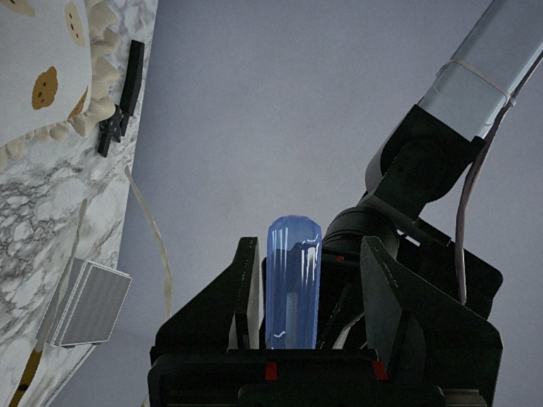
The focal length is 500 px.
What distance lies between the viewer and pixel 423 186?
1.150 ft

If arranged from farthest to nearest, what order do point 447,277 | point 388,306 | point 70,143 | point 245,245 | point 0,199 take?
point 70,143 → point 0,199 → point 447,277 → point 245,245 → point 388,306

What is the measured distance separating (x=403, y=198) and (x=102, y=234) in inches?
22.39

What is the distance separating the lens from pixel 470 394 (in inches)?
5.07

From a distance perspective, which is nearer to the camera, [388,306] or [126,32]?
[388,306]

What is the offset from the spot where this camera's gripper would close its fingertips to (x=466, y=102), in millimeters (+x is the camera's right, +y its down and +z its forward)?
(127, -102, 151)

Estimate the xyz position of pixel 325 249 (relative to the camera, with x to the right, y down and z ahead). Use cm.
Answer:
(3.1, 2.7, 28.9)

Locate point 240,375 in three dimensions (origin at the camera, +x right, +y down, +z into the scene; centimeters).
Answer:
(-0.8, 4.6, 13.3)

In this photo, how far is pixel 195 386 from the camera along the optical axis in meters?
0.131

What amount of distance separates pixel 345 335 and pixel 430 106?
0.646ft

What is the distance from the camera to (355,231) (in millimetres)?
355

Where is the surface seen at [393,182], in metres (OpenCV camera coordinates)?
(0.086, -0.015, 0.351)

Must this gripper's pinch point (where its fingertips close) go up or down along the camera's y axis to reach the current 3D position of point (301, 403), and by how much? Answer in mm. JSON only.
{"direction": "down", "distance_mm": 20}

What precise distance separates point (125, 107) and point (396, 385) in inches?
25.36

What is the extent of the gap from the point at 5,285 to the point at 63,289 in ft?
1.256

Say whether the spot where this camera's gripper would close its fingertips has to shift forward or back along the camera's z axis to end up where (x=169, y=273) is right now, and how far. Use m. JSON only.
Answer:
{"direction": "forward", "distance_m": 0.032}

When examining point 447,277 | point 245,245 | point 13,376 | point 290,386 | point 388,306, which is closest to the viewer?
point 290,386

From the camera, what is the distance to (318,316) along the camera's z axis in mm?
290

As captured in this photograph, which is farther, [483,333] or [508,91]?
[508,91]

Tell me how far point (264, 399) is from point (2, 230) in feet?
1.590

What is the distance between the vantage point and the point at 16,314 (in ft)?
1.966

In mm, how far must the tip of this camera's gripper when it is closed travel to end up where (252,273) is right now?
45

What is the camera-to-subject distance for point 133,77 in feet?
2.249

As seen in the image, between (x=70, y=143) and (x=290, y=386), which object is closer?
(x=290, y=386)

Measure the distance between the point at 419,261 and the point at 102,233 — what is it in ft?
1.847

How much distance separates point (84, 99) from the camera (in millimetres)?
482

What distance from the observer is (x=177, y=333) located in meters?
0.140
